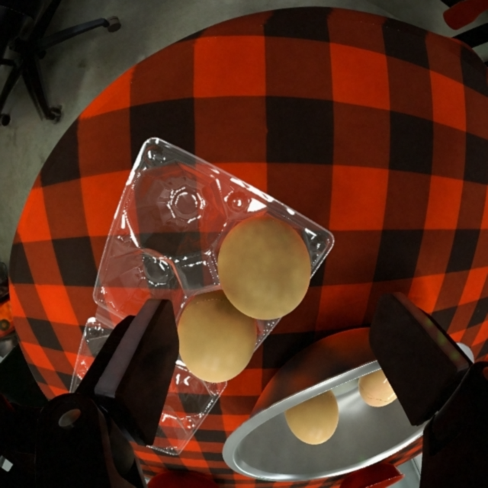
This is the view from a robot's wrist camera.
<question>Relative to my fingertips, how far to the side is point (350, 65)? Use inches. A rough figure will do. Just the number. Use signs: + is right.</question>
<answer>+2</answer>
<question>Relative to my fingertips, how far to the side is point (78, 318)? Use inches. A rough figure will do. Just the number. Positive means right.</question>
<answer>-6</answer>
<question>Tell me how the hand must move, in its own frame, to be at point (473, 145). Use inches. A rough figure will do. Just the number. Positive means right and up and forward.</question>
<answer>(+7, +3, +3)</answer>
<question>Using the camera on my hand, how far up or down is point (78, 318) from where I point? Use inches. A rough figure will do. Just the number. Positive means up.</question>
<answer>-3</answer>
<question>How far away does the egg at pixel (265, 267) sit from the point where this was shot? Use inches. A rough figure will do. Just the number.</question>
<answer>3</answer>
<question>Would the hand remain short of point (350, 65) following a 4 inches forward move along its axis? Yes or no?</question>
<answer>no</answer>
